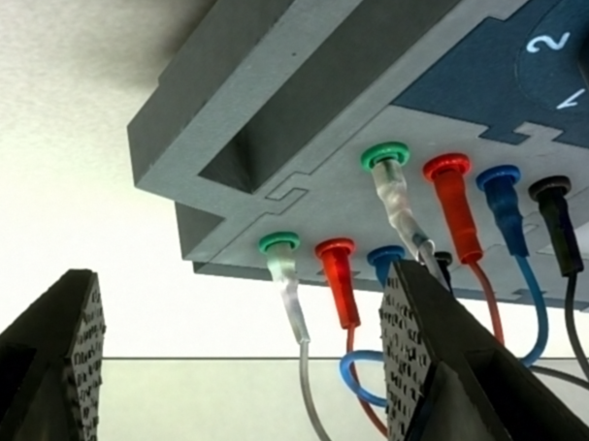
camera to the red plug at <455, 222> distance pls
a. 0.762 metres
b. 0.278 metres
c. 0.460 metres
b. 0.278 metres
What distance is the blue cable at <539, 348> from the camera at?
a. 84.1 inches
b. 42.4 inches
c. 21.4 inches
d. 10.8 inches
d. 10.8 inches
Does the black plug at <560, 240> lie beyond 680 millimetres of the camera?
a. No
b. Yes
a. No
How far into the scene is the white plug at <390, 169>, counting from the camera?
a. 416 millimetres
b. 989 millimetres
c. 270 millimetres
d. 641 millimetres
c. 270 millimetres
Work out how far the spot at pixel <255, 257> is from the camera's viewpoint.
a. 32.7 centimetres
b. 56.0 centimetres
a. 32.7 centimetres
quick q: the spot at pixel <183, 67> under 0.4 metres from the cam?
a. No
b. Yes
b. Yes
